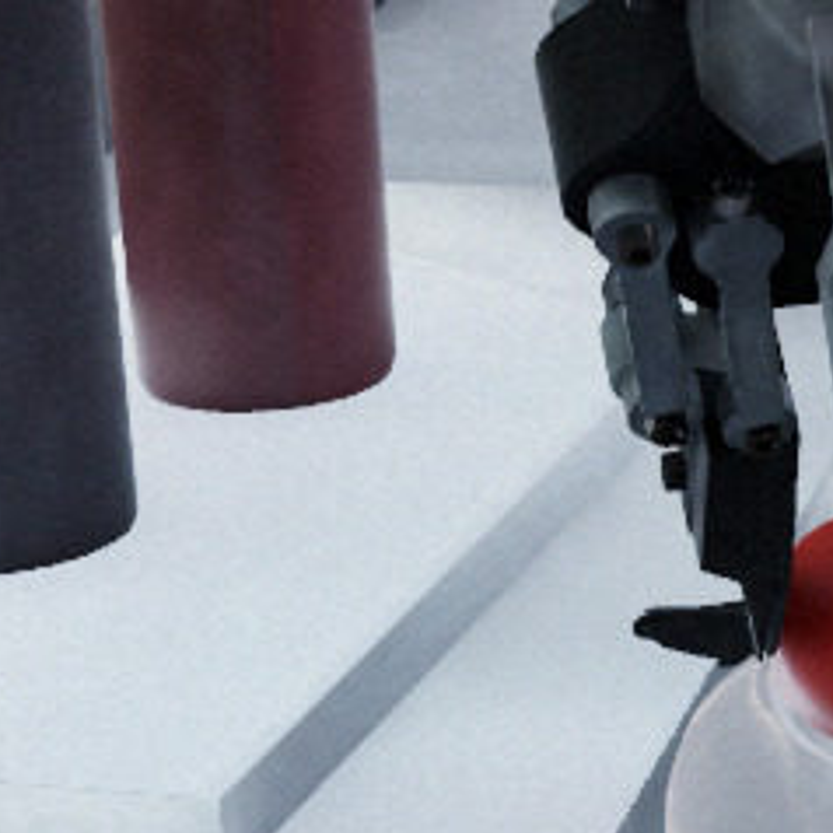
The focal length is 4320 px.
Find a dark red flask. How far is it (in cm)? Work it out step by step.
Position in the image: (215, 92)
Edge pixels: (119, 211), (384, 192)
Size in the image = sqrt((384 - 119)^2 + (211 - 192)^2) = 266 px
Real size ≈ 6.6 cm
Distance = focal length * real size / size in the image = 4320 * 6.6 / 266 = 107.2 cm
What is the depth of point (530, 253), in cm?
121.2
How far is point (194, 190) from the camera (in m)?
1.062
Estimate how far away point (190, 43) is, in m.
1.048
